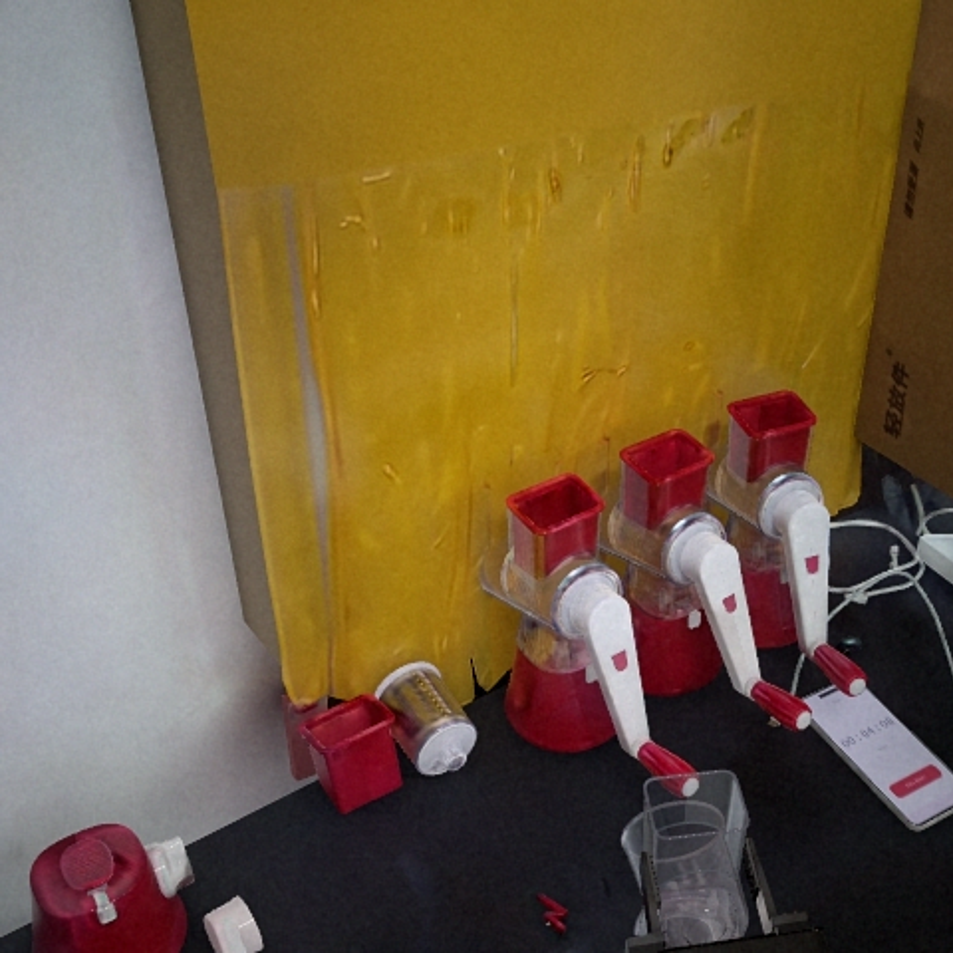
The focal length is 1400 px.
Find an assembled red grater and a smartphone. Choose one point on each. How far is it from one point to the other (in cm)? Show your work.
Assembled red grater: pixel (680, 628), depth ~ 125.9 cm
Smartphone: pixel (870, 739), depth ~ 125.2 cm
Offset across the image ~ 19.7 cm
Depth offset = 125.9 - 125.2 = 0.7 cm
Distance = sqrt(offset across the image**2 + depth offset**2) = sqrt(19.7**2 + 0.7**2) = 19.7 cm
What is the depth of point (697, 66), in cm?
108.2
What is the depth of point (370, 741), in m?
1.16
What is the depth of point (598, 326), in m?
1.16
